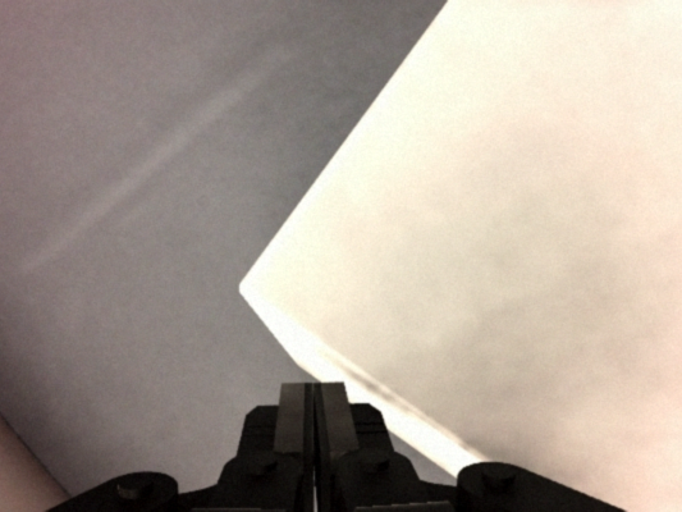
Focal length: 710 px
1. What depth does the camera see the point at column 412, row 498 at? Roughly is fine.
approx. 4 inches
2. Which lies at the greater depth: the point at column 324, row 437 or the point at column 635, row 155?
the point at column 635, row 155
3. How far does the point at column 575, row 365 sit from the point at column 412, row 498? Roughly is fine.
approx. 2 inches
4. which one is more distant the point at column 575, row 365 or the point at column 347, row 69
the point at column 347, row 69
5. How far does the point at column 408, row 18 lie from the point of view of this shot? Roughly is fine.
approx. 17 inches
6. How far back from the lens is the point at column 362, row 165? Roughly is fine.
approx. 6 inches
